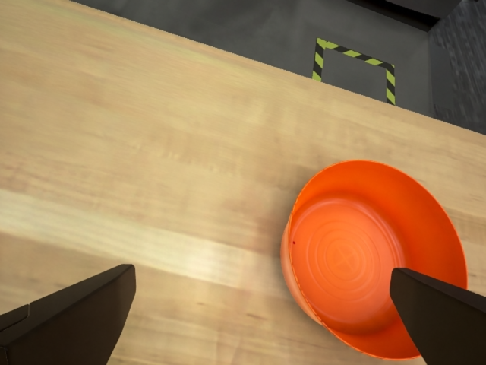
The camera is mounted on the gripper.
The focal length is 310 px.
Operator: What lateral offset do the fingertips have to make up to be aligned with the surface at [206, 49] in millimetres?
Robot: left by 38
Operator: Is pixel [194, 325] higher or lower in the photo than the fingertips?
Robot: lower
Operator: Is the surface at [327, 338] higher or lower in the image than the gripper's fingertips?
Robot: lower
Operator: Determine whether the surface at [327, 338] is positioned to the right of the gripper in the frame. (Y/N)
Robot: Y
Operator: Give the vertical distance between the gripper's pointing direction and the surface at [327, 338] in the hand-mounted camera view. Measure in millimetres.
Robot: down by 90
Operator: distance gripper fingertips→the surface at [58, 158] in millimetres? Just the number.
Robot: 180
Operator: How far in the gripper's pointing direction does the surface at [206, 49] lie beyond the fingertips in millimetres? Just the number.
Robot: 201
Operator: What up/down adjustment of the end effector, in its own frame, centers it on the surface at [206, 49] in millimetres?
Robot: up by 114
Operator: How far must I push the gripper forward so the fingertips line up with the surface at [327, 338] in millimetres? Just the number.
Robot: 85
